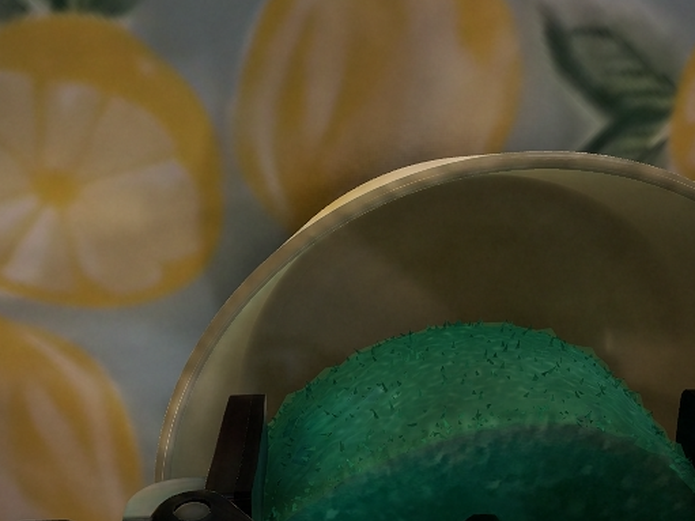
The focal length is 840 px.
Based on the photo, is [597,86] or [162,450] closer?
[162,450]

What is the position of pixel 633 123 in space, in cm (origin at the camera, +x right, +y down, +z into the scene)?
(7.4, -3.5, 21.6)

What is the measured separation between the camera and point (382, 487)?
0.460 ft

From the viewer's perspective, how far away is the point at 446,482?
0.462 ft

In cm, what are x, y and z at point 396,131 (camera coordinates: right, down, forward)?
(1.2, -3.3, 21.2)

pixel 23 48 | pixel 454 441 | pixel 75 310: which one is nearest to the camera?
pixel 454 441

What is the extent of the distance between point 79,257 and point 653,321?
150 millimetres

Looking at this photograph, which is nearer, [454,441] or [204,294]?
[454,441]

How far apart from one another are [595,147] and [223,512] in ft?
0.479

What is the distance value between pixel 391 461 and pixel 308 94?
0.102 meters

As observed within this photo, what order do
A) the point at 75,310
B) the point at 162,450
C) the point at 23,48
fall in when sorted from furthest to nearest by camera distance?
the point at 75,310, the point at 23,48, the point at 162,450

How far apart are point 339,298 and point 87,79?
8.2 cm

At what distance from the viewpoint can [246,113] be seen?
207mm

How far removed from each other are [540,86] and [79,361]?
14.0 cm

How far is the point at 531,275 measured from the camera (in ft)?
0.723

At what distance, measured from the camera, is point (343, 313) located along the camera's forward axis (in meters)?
0.220

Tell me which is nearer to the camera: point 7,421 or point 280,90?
point 280,90

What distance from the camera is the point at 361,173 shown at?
0.215 meters

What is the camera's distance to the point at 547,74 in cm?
21.0

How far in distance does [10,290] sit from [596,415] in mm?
150

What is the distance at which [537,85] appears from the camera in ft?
0.691

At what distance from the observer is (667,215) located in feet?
0.577

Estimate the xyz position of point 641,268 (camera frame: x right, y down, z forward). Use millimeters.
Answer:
(75, 2, 213)
